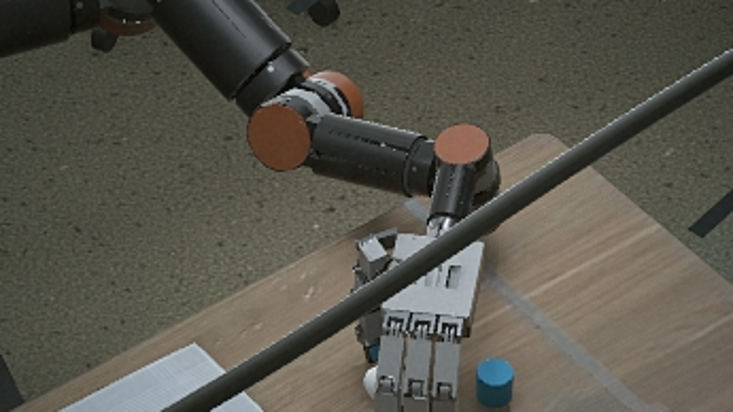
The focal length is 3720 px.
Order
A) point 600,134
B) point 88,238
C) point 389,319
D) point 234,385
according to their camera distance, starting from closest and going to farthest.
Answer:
point 234,385 → point 600,134 → point 389,319 → point 88,238

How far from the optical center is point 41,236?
583.6cm

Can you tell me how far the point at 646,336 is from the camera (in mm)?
4384

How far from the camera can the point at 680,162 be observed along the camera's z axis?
5963 millimetres

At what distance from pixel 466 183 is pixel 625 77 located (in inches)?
72.40

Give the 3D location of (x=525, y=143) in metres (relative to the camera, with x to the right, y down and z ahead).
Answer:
(0.198, -0.078, 4.630)

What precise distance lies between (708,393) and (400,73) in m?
1.89

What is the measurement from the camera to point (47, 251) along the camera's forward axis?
581.1 cm

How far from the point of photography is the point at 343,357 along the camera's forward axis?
4358 mm

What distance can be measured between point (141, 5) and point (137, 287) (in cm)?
121.0

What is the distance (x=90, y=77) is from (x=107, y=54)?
6.4 cm

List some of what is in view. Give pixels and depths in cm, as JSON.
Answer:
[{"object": "blue cylinder", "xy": [498, 374], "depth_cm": 428.3}]

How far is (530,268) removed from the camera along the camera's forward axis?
4.47 meters

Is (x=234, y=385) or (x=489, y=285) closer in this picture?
(x=234, y=385)

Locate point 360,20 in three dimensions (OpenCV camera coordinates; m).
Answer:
(-0.011, -0.310, 6.217)

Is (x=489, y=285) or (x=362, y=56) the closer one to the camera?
(x=489, y=285)

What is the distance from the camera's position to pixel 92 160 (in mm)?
5965

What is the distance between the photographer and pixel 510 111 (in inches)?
238.25
